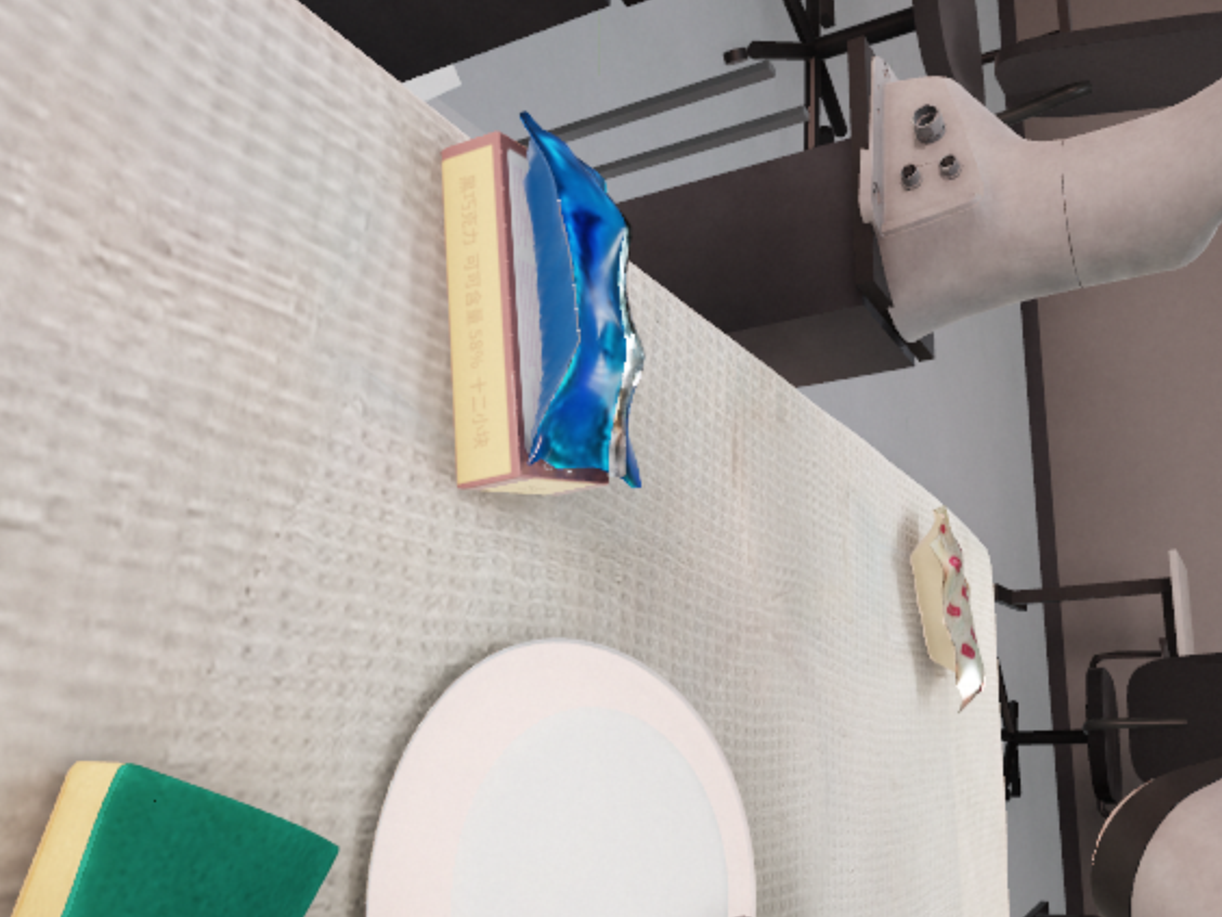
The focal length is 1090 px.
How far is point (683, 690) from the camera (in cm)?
50.7
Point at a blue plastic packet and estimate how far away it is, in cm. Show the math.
Pixel: (592, 408)
Endpoints: (581, 160), (587, 468)
Span in pixels = √((587 - 581)² + (468 - 160)²) = 308 px
Physical span ≈ 10.5 cm
Distance = focal length × physical span / span in pixels = 1090 × 10.5 / 308 = 37.2 cm
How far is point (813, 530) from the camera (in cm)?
67.9
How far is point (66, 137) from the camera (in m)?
0.254
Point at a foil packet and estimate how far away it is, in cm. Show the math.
Pixel: (937, 605)
Endpoints: (930, 529), (966, 706)
Span in pixels = √((966 - 930)² + (706 - 529)²) = 181 px
Physical span ≈ 14.2 cm
Distance = focal length × physical span / span in pixels = 1090 × 14.2 / 181 = 85.5 cm
